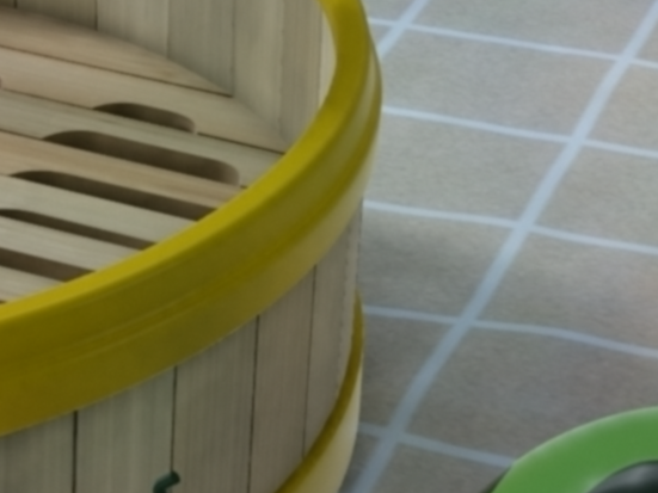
Where along the depth axis is the surface at (98, 418), counting from the camera in cm? Roughly is fine. Say it as you would aloud.
thirty-nine centimetres
Which has the larger distance to the camera, the surface at (511, 202) or the surface at (352, 476)?
the surface at (511, 202)
how far away is the surface at (356, 401) from the camera in this shot
Measure in cm. Roughly is fine. Say it as you would aloud.
forty-seven centimetres
Let me know the depth of the surface at (403, 263). Measure in cm. Roughly is fine. Say it as you would aloud.
fifty-three centimetres
Could you estimate how far the surface at (339, 42) is from the camera in cm? Roughly is fine. Say it as you would aloud.
forty-five centimetres
Does the surface at (623, 259) fall at a range of less than 100 centimetres from the camera? Reply YES or NO.
YES
